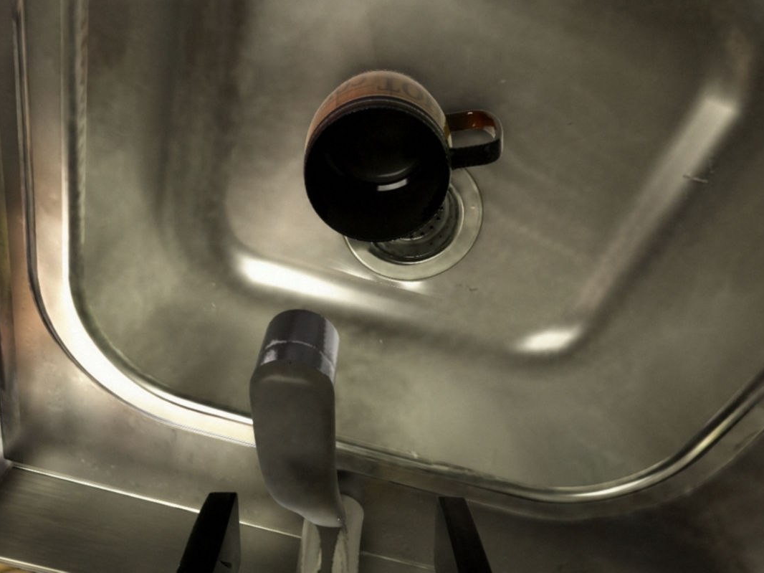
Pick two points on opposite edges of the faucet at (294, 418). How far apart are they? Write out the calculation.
Real span ≈ 2.4 cm
Endpoints: (252, 420), (335, 417)
Span in the image = √((335 − 252)² + (420 − 417)²) = 83 px
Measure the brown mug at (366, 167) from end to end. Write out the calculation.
Real span ≈ 10.0 cm
Endpoints: (316, 213), (438, 105)
Span in the image = √((438 − 316)² + (213 − 105)²) = 163 px
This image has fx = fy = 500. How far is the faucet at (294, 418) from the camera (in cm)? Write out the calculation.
Depth = focal length × real span ÷ span in the image = 500 × 2.4 ÷ 83 = 14.5 cm
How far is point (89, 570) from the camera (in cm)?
34.9
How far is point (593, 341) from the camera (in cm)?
44.1
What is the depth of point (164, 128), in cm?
34.8
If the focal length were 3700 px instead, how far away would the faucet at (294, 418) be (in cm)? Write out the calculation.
Depth = focal length × real span ÷ span in the image = 3700 × 2.4 ÷ 83 = 107.0 cm
